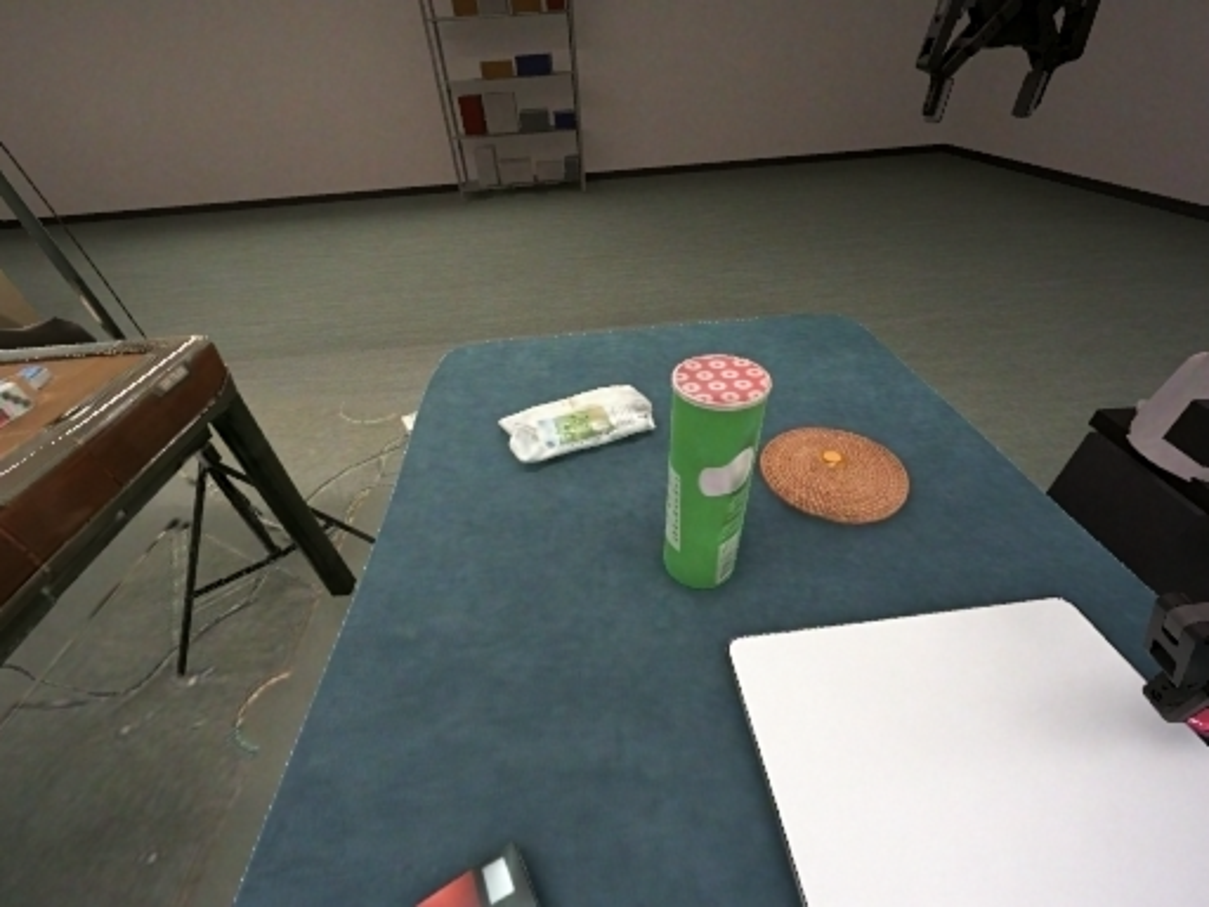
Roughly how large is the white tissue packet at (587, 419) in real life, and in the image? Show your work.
Physical span ≈ 18.6 cm
Edge pixels: (510, 442), (649, 402)
Apparent span = √((649 - 510)² + (442 - 402)²) = 145 px
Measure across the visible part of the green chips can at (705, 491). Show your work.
Physical span ≈ 6.3 cm
Edge pixels: (668, 488), (748, 496)
Apparent span = √((748 - 668)² + (496 - 488)²) = 80 px
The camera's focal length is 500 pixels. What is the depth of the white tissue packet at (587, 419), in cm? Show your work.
Distance from the camera = focal length · physical span / apparent span = 500 · 18.6 / 145 = 64.1 cm
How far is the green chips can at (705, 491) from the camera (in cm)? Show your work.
Distance from the camera = focal length · physical span / apparent span = 500 · 6.3 / 80 = 39.4 cm
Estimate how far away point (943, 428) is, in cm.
62.0
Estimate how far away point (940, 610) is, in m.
0.419
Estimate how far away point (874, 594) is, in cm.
44.6
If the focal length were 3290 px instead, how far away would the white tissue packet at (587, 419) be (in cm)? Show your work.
Distance from the camera = focal length · physical span / apparent span = 3290 · 18.6 / 145 = 422.0 cm
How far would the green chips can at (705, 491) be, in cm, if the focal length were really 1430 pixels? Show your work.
Distance from the camera = focal length · physical span / apparent span = 1430 · 6.3 / 80 = 112.6 cm
